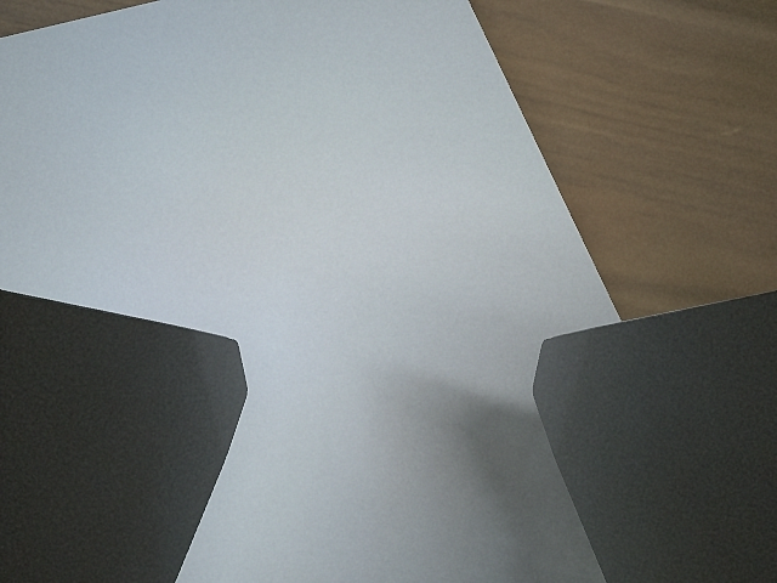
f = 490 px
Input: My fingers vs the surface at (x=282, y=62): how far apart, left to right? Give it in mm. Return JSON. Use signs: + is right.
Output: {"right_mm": -39}
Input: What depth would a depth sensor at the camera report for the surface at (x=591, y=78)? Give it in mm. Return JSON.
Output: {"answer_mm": 178}
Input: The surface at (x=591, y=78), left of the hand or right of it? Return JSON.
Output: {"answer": "right"}
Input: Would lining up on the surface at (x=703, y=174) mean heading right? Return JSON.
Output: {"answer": true}
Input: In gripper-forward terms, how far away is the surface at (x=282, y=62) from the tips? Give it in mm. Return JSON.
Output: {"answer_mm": 132}
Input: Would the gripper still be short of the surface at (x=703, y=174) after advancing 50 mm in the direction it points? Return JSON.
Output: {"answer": true}
